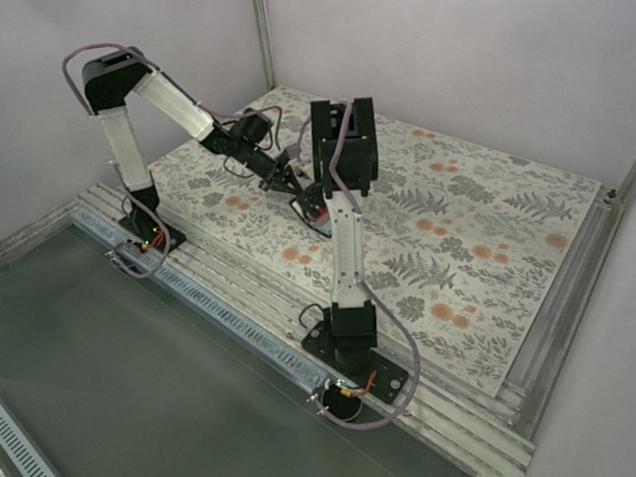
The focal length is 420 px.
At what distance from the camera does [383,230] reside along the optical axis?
1.019 metres

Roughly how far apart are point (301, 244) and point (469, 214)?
1.369ft

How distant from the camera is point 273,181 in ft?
3.344

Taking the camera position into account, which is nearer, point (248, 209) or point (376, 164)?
point (376, 164)

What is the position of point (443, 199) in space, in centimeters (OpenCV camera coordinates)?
(32.0, -9.8, 108.1)

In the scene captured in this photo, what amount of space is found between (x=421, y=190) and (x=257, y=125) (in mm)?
456

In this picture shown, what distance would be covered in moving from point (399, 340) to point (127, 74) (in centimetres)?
70.9

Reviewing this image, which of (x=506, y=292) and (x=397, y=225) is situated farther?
(x=397, y=225)

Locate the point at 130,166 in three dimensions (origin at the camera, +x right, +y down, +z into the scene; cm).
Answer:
(-40.5, -15.5, 91.6)

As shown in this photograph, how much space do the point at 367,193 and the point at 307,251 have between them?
0.412 metres

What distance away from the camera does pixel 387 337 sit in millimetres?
817

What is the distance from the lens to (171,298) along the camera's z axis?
3.196 feet

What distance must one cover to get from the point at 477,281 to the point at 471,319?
0.100m

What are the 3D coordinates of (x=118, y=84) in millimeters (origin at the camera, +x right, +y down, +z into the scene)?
(-369, -284, 785)

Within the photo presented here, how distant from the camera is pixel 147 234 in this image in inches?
40.78

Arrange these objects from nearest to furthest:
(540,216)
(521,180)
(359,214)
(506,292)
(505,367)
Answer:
(359,214) < (505,367) < (506,292) < (540,216) < (521,180)

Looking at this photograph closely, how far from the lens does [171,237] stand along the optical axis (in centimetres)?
103.6

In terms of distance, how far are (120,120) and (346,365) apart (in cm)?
64.4

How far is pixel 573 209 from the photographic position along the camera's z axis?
1.023 m

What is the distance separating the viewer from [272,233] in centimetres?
103.8

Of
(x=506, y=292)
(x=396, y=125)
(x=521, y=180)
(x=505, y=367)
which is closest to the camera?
(x=505, y=367)

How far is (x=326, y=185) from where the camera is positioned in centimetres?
59.3

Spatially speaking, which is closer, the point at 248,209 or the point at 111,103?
the point at 111,103
